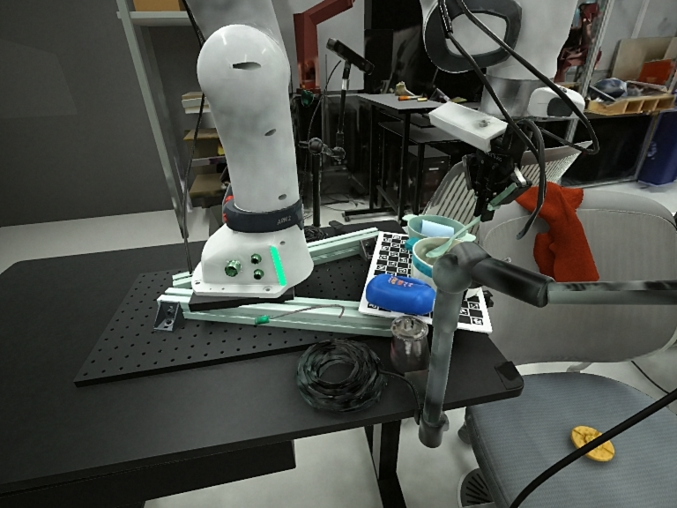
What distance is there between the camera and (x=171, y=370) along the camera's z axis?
1.760ft

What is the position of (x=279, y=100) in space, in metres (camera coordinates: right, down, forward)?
(-0.075, -0.197, 0.448)

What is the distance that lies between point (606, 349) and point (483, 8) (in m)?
0.837

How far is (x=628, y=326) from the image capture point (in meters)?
0.797

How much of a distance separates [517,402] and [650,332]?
332 millimetres

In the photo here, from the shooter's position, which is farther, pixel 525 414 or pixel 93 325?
pixel 525 414

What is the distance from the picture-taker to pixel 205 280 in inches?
23.95

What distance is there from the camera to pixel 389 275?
1.881 feet

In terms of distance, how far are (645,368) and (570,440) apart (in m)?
1.108

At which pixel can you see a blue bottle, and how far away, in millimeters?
(411, 289), 532 millimeters

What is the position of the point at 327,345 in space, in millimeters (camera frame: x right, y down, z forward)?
(-17, 142, 541)

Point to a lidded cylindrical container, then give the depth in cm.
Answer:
(416, 326), 49.8 cm

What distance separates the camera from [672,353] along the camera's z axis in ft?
5.084

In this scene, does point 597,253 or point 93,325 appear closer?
point 93,325

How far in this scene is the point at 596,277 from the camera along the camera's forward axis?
2.213 ft

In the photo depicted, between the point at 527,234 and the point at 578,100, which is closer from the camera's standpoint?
the point at 578,100

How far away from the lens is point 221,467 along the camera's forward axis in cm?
51.8

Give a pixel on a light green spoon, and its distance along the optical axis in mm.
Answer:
(438,253), 625 mm

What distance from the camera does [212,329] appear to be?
0.602m

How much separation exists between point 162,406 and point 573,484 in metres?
0.746
